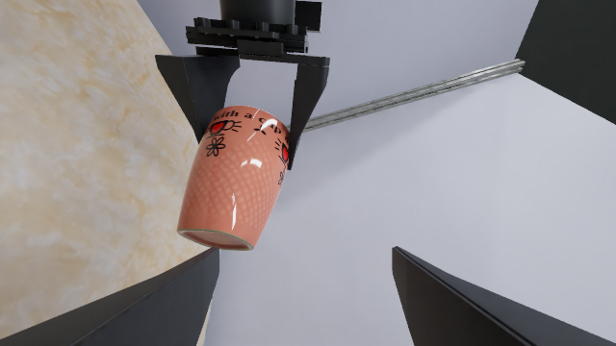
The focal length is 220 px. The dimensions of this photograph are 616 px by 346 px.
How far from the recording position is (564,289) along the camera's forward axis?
0.327 metres

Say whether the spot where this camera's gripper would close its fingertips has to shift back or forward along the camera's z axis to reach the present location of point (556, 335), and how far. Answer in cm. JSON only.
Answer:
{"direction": "back", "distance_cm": 5.4}

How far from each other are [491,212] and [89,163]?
0.661 m

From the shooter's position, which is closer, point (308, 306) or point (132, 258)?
point (132, 258)

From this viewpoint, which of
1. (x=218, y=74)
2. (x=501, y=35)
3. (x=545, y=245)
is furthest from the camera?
(x=501, y=35)

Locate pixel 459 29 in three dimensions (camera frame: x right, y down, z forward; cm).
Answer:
(41.6, -39.5, 59.5)

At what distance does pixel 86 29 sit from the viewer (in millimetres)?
317

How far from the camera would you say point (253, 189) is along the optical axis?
0.440 ft

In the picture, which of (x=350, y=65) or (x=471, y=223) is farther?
(x=350, y=65)

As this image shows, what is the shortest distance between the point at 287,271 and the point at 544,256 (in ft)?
1.476

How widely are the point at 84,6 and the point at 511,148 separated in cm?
85.1

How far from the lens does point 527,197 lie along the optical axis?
42.6cm

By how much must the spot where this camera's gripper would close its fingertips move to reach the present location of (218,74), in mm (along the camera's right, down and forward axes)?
(-78, -125, 96)

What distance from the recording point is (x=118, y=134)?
0.326 meters

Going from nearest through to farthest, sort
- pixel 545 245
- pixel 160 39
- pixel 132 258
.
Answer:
pixel 132 258
pixel 545 245
pixel 160 39

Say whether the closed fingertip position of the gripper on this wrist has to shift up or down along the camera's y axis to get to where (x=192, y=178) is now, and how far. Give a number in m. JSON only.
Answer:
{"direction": "up", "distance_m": 0.035}

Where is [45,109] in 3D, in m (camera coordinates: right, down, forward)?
(-0.298, -0.073, 0.246)

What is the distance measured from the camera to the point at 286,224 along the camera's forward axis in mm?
529

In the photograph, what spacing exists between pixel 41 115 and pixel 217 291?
0.401m

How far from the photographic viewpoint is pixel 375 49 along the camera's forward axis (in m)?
0.611

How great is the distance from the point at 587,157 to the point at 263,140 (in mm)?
678

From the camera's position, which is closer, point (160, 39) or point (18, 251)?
point (18, 251)

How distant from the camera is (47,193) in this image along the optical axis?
9.03 inches

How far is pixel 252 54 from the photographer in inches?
5.58

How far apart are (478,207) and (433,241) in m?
0.123

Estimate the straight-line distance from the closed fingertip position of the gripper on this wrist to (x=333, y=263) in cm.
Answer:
37.8

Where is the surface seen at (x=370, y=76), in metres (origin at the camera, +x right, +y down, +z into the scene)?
(0.190, -0.296, 0.665)
